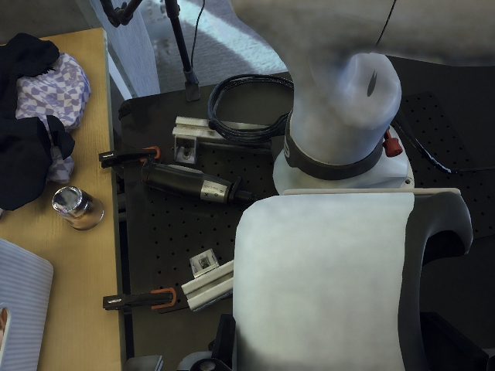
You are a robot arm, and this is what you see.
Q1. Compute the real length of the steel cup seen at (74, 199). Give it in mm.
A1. 87 mm

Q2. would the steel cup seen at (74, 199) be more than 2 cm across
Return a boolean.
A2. True

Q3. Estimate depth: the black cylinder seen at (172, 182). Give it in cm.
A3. 56.8 cm

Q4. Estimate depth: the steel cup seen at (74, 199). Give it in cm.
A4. 53.6 cm

